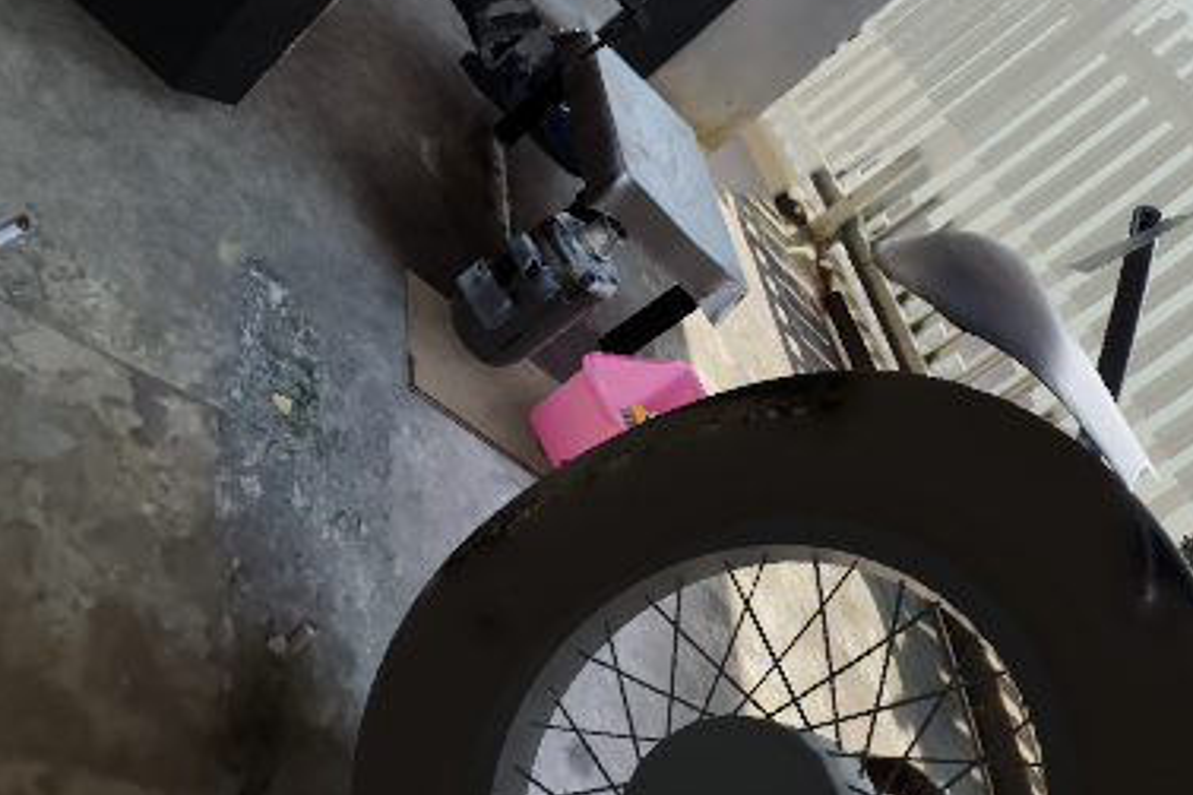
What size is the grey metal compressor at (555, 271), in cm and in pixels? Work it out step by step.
Real size ≈ 23.3 cm
Endpoints: (459, 340), (622, 224)
Size in pixels = √((622 − 459)² + (340 − 224)²) = 200 px
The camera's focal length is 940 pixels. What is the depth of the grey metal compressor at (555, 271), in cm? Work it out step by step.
Distance = focal length × real size / size in pixels = 940 × 23.3 / 200 = 109.5 cm
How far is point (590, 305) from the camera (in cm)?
105.7
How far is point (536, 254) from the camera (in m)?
1.03
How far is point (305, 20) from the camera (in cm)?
91.8
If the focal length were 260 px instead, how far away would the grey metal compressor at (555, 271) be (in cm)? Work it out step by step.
Distance = focal length × real size / size in pixels = 260 × 23.3 / 200 = 30.3 cm
